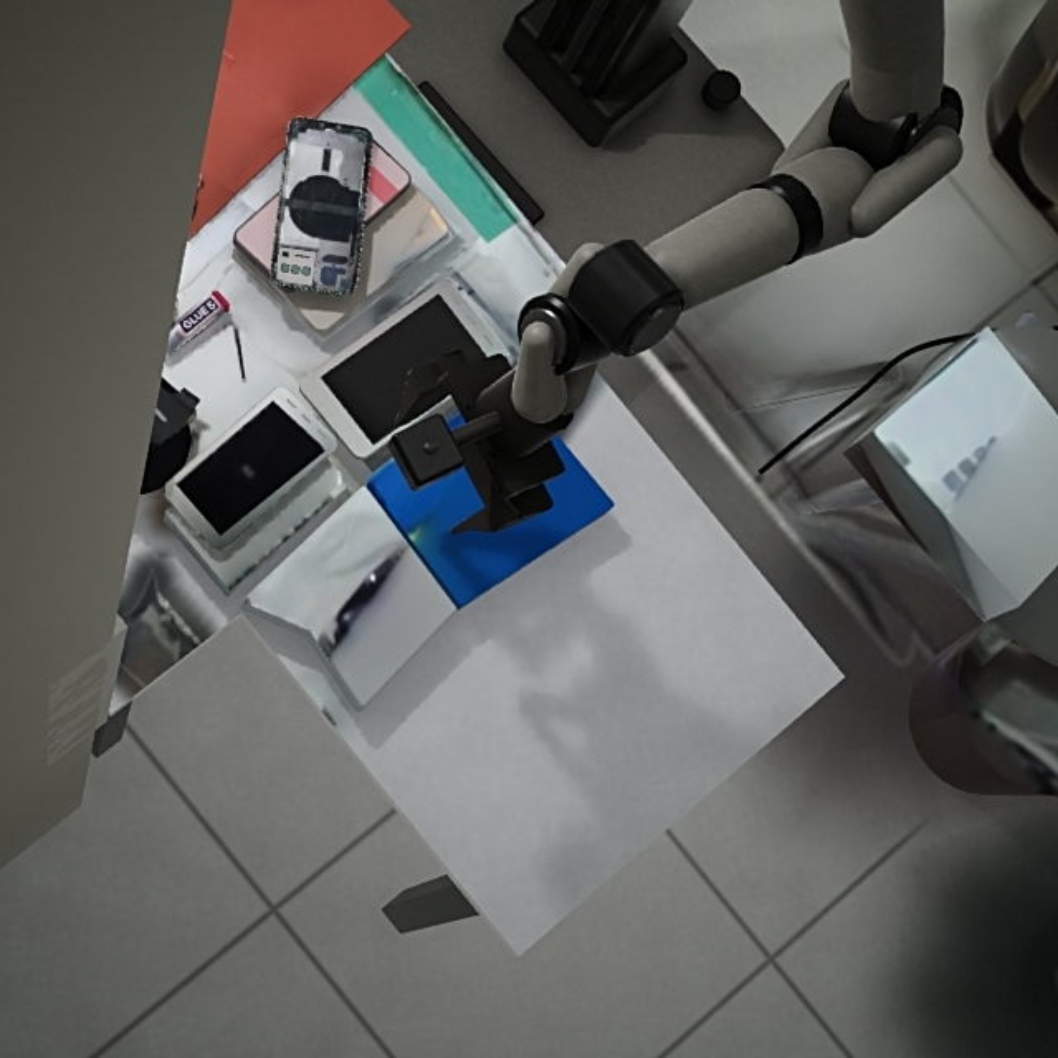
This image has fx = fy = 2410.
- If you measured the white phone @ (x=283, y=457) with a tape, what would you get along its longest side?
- 0.4 ft.
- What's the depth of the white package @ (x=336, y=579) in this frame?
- 6.2 ft.
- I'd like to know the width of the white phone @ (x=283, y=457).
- 0.2 ft.
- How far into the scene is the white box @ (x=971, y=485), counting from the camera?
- 7.8 ft.
